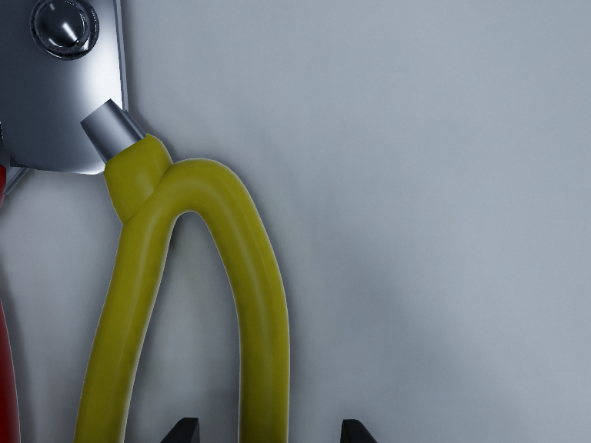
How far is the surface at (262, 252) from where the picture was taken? 4.2 inches, roughly.
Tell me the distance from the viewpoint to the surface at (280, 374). Roughly 4.3 inches from the viewpoint.
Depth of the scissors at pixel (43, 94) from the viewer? The depth is 4.0 inches.
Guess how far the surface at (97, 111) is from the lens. About 4.0 inches from the camera.
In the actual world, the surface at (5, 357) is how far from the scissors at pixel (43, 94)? 1.9 inches or so.
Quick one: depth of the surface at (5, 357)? Roughly 4.4 inches.
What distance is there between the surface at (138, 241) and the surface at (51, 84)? Close to 1.2 inches.
